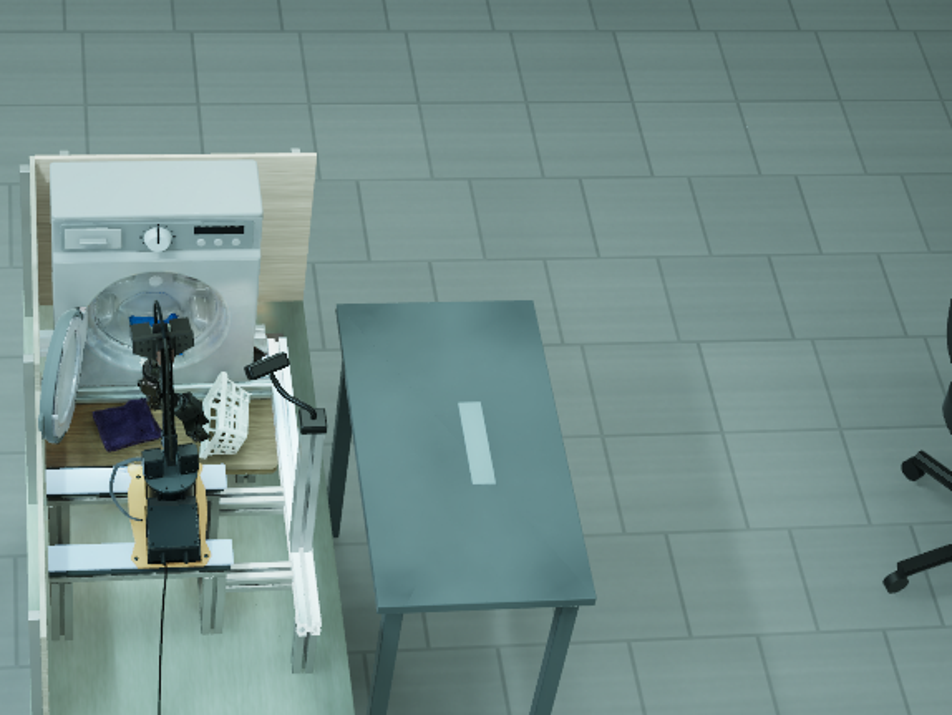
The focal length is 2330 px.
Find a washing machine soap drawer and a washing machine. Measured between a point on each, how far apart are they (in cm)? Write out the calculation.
Washing machine soap drawer: pixel (110, 241), depth ≈ 419.1 cm
Washing machine: pixel (229, 206), depth ≈ 419.7 cm
Offset in the image plane ≈ 22.3 cm
Depth offset = 419.7 − 419.1 = 0.6 cm
Total distance = √(offset in the image plane² + depth offset²) = √(22.3² + 0.6²) = 22.3 cm
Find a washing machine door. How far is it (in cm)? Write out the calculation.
Location: (58, 362)
Edges: (50, 442), (72, 308)
Apparent size = √((72 − 50)² + (442 − 308)²) = 136 px
Real size ≈ 24.4 cm
Distance = focal length × real size / apparent size = 2330 × 24.4 / 136 = 418.0 cm
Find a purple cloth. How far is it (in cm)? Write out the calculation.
Location: (130, 430)
Edges: (99, 433), (154, 416)
Apparent size = √((154 − 99)² + (433 − 416)²) = 58 px
Real size ≈ 11.1 cm
Distance = focal length × real size / apparent size = 2330 × 11.1 / 58 = 445.9 cm
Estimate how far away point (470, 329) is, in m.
4.898
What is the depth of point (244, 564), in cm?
422.4
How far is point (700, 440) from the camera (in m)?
5.748
